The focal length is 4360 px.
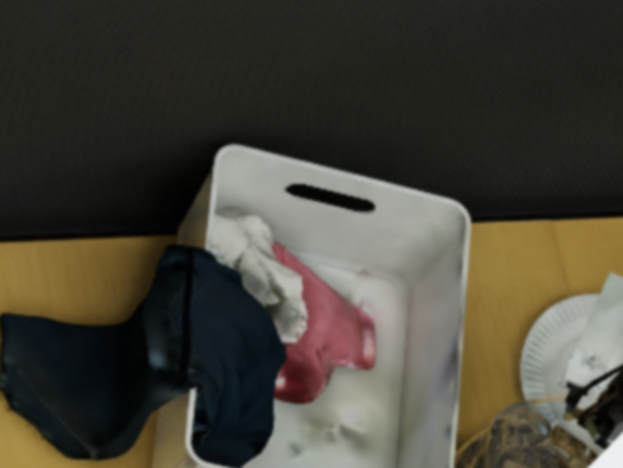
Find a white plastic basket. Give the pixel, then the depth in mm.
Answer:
(373,431), 4652 mm

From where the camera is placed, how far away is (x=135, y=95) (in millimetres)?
4470

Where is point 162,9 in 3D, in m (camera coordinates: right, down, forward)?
(-0.147, -0.222, 4.310)

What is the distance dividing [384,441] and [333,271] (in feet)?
0.671

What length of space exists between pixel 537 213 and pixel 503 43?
0.447m

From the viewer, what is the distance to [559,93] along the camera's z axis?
184.46 inches

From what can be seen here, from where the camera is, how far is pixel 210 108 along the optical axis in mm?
4536

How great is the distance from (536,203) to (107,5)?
822 millimetres

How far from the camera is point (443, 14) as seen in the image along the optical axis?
4452mm

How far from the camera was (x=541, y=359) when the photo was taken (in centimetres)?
476.1

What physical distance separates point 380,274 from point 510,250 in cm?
16.7

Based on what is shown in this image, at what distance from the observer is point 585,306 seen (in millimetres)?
4810

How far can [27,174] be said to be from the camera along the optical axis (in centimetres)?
458.5

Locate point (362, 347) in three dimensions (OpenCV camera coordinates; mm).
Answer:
(54, 122, 4682)

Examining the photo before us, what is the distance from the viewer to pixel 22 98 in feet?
14.509

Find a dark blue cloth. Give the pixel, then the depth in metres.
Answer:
(173,326), 4.427 metres

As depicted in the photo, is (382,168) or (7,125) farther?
(382,168)
